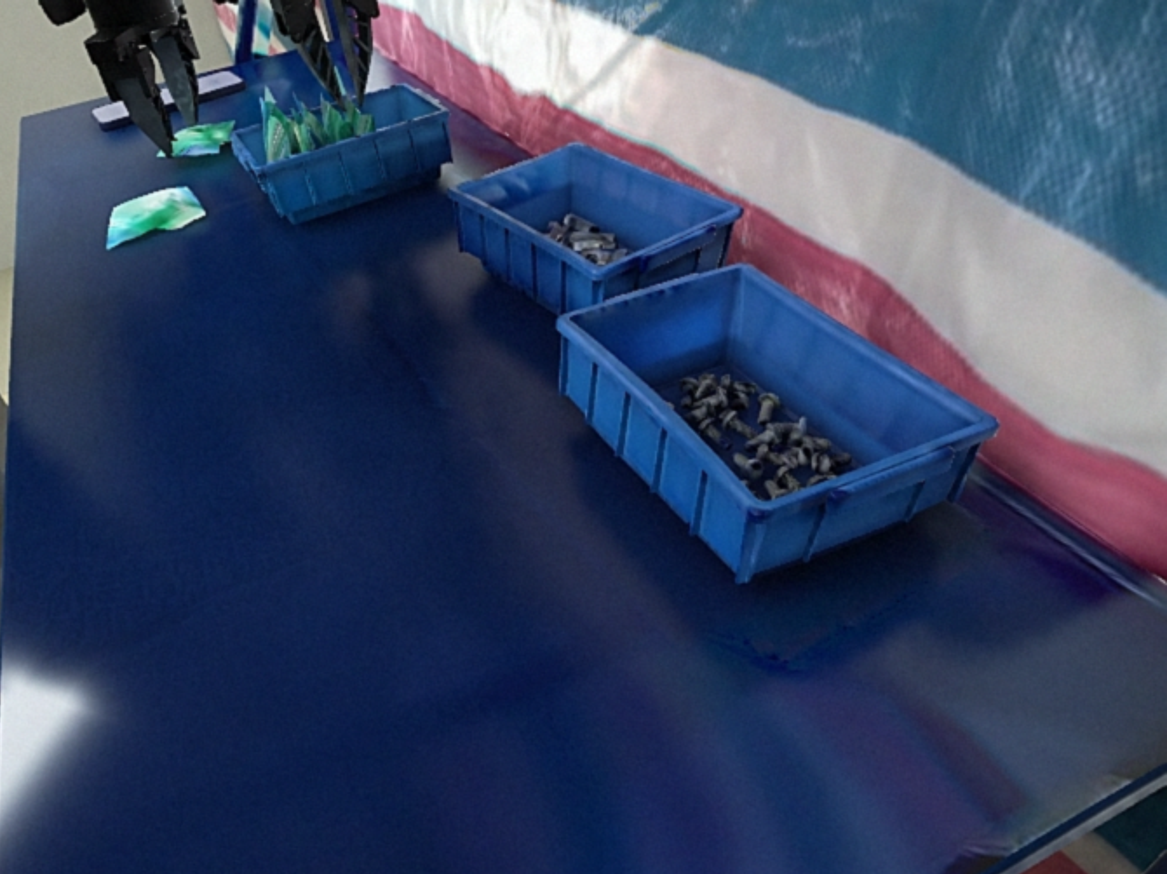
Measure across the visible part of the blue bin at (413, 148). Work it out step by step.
Real size: about 15.5 cm
Opposite edges: (253, 181), (447, 125)
Size in pixels = sqrt((447 - 253)^2 + (181 - 125)^2) = 202 px
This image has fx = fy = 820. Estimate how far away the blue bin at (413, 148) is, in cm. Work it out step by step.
Depth = focal length * real size / size in pixels = 820 * 15.5 / 202 = 62.9 cm
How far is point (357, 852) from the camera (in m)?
0.248
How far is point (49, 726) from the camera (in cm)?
29.9
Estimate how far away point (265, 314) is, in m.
0.508
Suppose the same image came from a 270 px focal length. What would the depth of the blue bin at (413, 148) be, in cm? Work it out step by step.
Depth = focal length * real size / size in pixels = 270 * 15.5 / 202 = 20.7 cm
